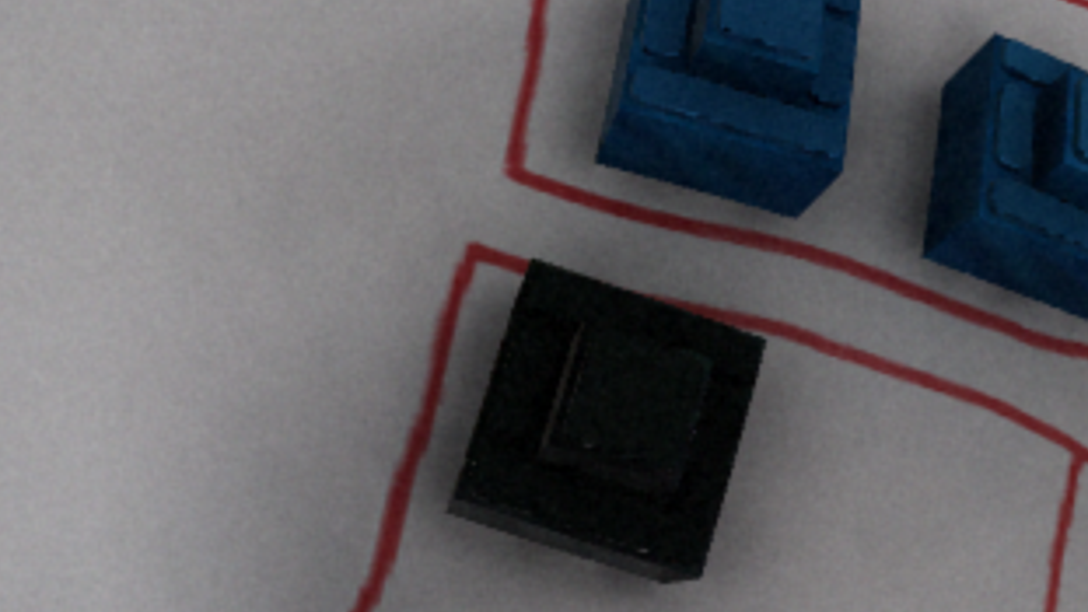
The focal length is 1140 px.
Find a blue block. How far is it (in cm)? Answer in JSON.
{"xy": [1019, 208], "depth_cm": 14.1}
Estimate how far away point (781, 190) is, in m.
0.153
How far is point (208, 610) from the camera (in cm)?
15.3
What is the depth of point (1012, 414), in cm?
15.9
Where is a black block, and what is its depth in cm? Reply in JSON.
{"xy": [638, 410], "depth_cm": 12.6}
